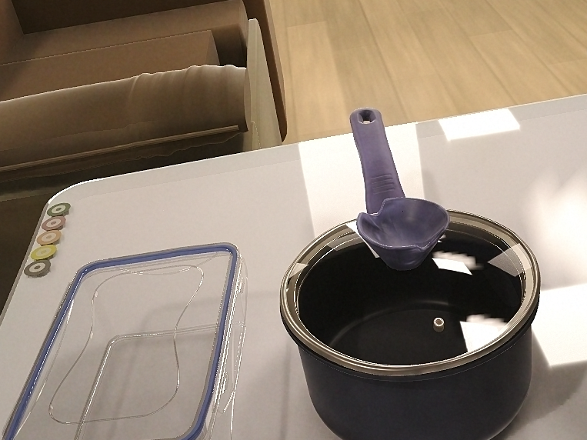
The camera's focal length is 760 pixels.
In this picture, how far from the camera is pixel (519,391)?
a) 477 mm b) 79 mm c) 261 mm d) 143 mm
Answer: a
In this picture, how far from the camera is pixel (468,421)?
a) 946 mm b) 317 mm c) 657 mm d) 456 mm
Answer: d
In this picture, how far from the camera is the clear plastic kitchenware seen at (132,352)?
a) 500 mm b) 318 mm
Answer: a
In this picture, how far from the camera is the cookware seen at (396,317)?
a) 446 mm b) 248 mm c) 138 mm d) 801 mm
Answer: a
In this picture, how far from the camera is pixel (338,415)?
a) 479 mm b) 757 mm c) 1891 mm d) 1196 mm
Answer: a
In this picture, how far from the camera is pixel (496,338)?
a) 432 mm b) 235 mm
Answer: a
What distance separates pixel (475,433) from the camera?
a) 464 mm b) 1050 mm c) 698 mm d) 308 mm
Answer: a
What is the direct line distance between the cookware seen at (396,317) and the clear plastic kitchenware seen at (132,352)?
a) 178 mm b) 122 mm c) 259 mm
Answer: a
